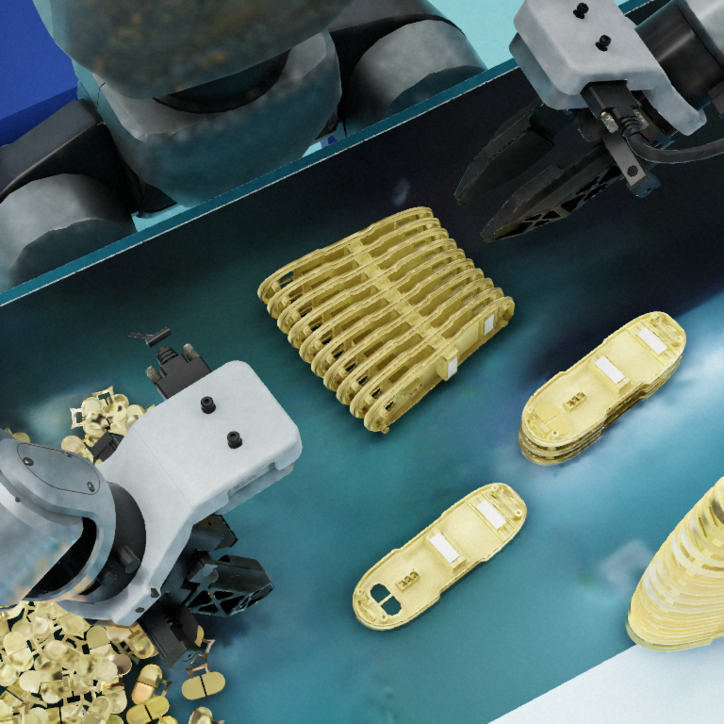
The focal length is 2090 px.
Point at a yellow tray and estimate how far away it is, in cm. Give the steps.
Location: (430, 370)
Edge pixels: (367, 427), (512, 301)
Apparent size = √((512 - 367)² + (427 - 301)²) = 192 px
Real size ≈ 9.8 cm
Distance from the camera = focal length · real size / apparent size = 2090 · 9.8 / 192 = 106.7 cm
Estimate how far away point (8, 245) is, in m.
1.148
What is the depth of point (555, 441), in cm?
100.4
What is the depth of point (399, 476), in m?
1.024
